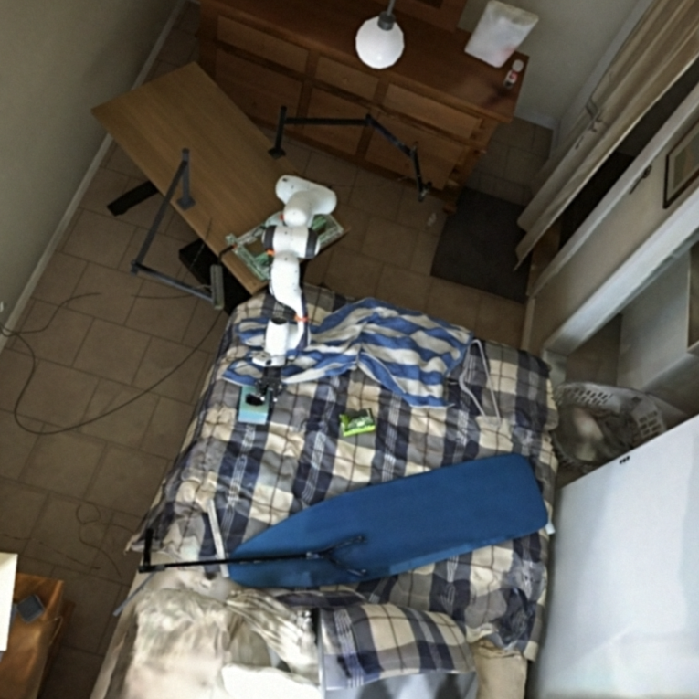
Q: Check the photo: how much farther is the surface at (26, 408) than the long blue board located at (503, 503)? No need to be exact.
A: 0.5 metres.
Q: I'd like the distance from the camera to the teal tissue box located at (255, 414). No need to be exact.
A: 3.0 metres.
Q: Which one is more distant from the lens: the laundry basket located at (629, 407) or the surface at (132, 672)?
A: The laundry basket located at (629, 407).
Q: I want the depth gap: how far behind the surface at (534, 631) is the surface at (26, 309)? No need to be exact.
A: 0.9 metres.
